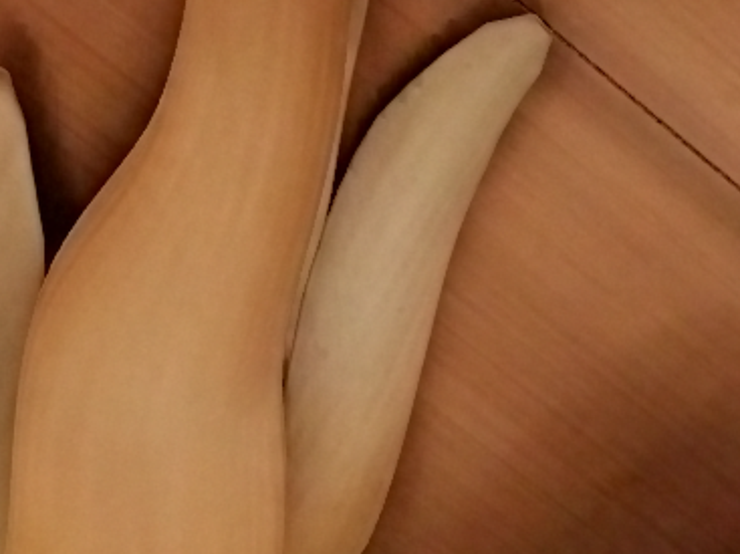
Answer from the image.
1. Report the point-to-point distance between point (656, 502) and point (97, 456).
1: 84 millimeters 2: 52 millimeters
1
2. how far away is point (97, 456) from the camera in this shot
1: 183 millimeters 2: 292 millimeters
1
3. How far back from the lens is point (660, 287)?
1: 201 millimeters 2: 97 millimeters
1
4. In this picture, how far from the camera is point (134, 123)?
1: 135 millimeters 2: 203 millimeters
2
